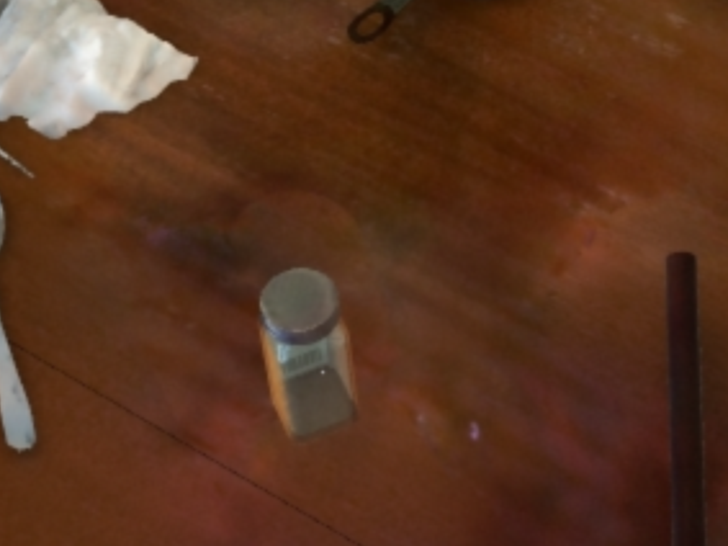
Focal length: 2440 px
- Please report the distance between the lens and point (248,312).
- Roughly 1.45 metres from the viewpoint.
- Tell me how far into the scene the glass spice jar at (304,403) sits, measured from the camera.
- 1.36 metres.
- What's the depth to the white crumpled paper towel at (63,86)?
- Looks like 1.55 metres.
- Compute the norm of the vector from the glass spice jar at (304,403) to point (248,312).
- Looks like 0.11 metres.
